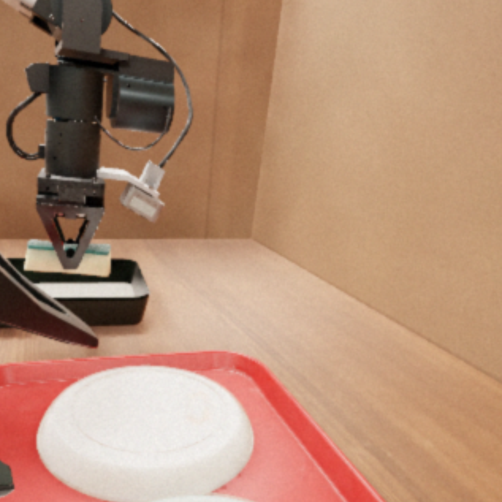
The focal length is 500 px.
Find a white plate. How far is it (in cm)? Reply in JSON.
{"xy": [192, 437], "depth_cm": 39.2}
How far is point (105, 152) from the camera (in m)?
1.043
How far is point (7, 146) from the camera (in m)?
0.981
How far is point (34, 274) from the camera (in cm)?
76.8
